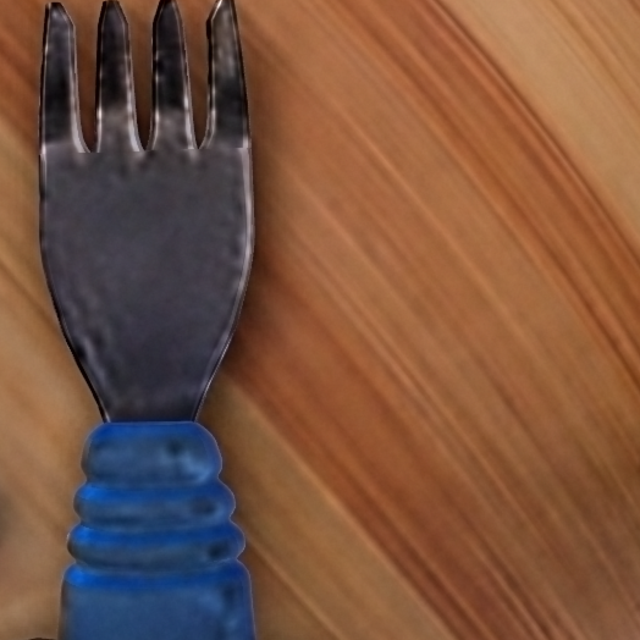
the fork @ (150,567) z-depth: 7.1 centimetres
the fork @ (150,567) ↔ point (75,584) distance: 0.9 centimetres
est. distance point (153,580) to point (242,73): 5.9 centimetres
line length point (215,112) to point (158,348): 2.9 centimetres
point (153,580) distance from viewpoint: 7.2 centimetres
